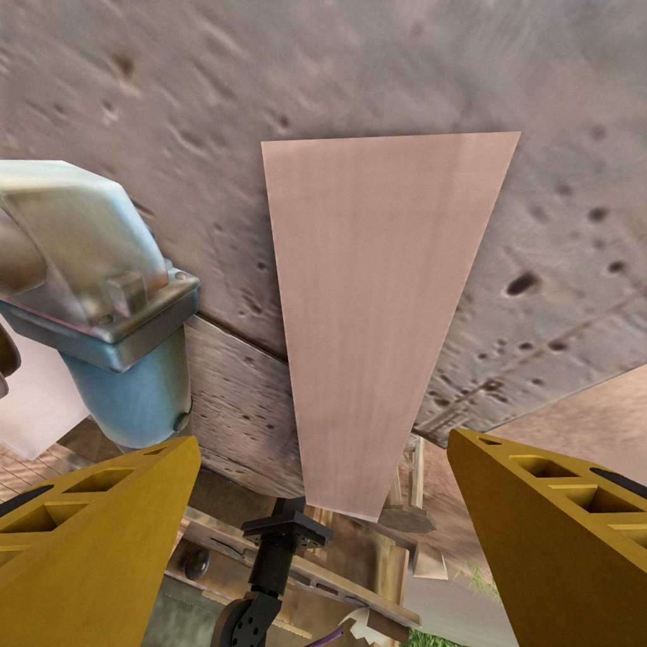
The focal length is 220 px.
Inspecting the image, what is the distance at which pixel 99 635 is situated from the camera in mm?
47

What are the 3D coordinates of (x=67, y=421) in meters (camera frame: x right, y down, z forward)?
(-0.223, 0.085, 0.193)

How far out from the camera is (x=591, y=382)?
125 millimetres

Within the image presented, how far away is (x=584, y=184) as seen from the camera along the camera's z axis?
0.271 feet

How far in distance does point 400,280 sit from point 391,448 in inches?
5.10

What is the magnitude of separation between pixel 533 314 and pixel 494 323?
0.017m

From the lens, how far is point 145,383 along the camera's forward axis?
13.3cm

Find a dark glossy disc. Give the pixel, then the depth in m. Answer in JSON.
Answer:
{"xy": [198, 557], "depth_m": 1.052}

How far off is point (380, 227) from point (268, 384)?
153 mm

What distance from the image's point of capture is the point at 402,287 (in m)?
0.095

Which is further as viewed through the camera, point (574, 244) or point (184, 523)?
point (184, 523)

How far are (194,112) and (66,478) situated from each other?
0.138 m

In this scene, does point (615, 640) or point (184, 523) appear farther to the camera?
point (184, 523)

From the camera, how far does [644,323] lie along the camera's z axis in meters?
0.103

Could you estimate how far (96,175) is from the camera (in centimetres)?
9.0

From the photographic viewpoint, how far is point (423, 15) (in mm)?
70

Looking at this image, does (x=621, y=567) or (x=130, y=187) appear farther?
(x=130, y=187)

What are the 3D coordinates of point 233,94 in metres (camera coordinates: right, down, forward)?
(-0.036, -0.093, 0.090)
